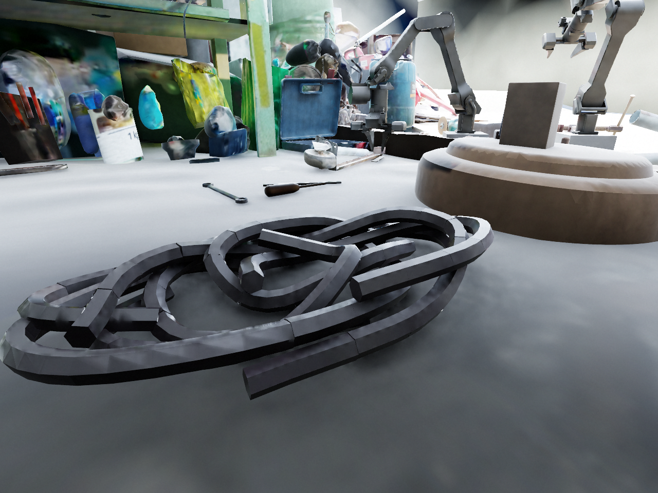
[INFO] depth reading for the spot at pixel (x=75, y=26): 137.5 centimeters
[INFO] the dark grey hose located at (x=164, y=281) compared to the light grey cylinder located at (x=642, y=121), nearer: The dark grey hose
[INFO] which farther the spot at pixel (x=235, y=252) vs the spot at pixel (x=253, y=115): The spot at pixel (x=253, y=115)
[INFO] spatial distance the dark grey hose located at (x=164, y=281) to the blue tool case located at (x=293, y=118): 138.8 centimeters
